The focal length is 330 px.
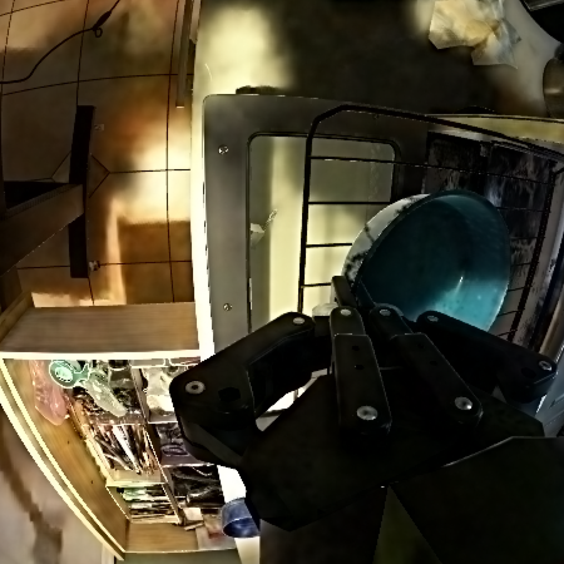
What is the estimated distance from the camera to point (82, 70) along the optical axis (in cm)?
88.1

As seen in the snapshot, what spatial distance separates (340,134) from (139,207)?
3.581 feet

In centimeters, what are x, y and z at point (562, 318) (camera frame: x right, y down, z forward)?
(16.6, 2.5, 14.7)

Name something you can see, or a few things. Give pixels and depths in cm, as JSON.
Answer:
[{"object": "open drawer", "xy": [15, 332], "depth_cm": 43.5}, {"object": "crumpled paper towel", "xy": [481, 10], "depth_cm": 26.7}]

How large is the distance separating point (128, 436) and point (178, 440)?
4.80 inches

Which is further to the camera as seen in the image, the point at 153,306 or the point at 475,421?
the point at 153,306

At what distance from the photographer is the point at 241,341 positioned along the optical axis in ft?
0.342

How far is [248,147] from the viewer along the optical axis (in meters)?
0.237

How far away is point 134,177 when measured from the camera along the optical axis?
110.1 cm

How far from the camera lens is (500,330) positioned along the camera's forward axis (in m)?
0.411

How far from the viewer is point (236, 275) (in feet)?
0.899

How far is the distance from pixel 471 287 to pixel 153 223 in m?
1.189

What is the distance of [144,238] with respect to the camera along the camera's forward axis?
1203 millimetres

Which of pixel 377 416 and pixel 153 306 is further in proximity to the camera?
pixel 153 306

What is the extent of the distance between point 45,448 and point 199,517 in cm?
54.8

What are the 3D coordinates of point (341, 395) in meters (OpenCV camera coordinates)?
(0.014, 0.028, 0.077)

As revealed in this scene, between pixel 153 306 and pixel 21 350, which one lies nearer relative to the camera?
pixel 21 350

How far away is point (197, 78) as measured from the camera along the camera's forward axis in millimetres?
261
